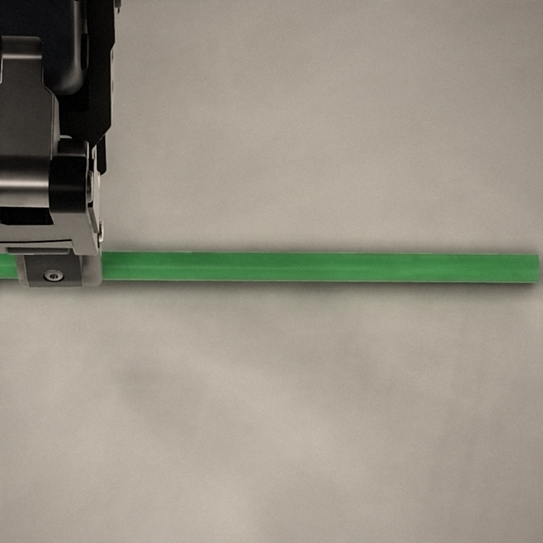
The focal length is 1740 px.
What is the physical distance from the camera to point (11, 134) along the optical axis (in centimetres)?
35.0

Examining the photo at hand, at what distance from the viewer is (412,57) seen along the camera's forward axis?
1.755ft

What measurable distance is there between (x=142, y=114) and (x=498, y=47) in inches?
4.43

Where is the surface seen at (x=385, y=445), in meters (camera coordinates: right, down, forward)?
(0.030, 0.046, 0.457)

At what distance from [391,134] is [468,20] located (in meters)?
0.05

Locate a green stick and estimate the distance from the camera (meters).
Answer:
(138,264), 0.479 meters

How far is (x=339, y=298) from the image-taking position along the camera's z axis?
0.48 meters

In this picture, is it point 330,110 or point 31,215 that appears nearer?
point 31,215

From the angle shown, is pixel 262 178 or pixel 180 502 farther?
pixel 262 178

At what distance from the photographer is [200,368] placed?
469 millimetres

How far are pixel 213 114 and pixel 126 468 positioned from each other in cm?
12.1

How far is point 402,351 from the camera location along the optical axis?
474 millimetres

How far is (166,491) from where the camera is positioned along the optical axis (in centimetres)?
44.8

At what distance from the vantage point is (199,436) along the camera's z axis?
0.46m

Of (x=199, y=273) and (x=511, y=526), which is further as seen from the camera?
(x=199, y=273)

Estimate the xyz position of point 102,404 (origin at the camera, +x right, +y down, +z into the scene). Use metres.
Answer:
(-0.045, 0.035, 0.462)

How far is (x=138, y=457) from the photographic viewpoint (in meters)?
0.45

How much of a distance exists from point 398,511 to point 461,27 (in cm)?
17.0
